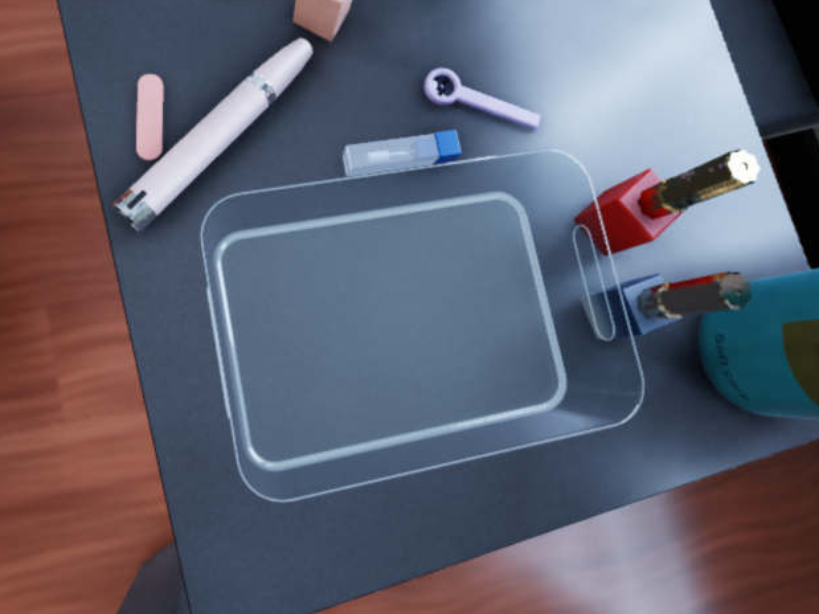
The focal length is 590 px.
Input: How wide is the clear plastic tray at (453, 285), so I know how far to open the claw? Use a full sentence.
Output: Edge to edge, the clear plastic tray at (453, 285) spans 0.134 metres.
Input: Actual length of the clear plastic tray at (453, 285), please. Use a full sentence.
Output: The longest visible dimension of the clear plastic tray at (453, 285) is 0.192 metres.
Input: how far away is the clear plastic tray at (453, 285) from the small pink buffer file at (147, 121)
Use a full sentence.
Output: The small pink buffer file at (147, 121) and the clear plastic tray at (453, 285) sit about 0.189 metres from each other.
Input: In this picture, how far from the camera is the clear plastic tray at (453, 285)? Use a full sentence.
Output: Relative to the camera, the clear plastic tray at (453, 285) sits at a depth of 0.325 metres.
